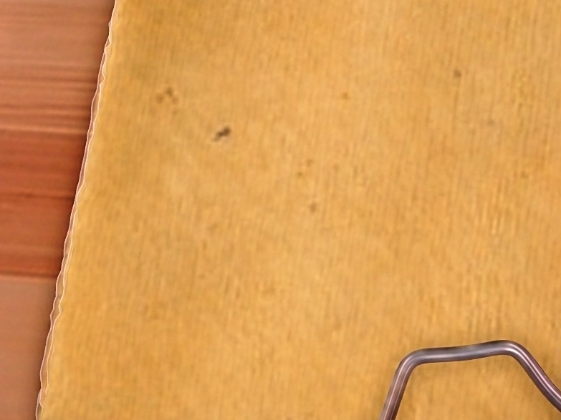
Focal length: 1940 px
Question: depth from camera for point (77, 184)
1) 38.6 centimeters
2) 368.0 centimeters
3) 81.8 centimeters
4) 173.5 centimeters
Answer: 1

Question: Straight-line distance, point (319, 411) to point (88, 249)?
1) 5.6 centimeters
2) 2.7 centimeters
Answer: 1

Question: Report the depth value at point (319, 411).
1) 24.5 centimeters
2) 36.2 centimeters
Answer: 2

Question: how far away is point (94, 152) from the camera in this shot
1) 24.1 centimeters
2) 38.3 centimeters
Answer: 2

Question: What distance is point (485, 45) from the camera at?
1) 77.2 centimeters
2) 38.3 centimeters
Answer: 2

Question: Let me know the depth of point (16, 211).
1) 38.8 centimeters
2) 79.2 centimeters
Answer: 1

Question: I want to know how far point (526, 221) is from the camera.
1) 76.0 centimeters
2) 155.8 centimeters
3) 37.1 centimeters
4) 319.5 centimeters
Answer: 3

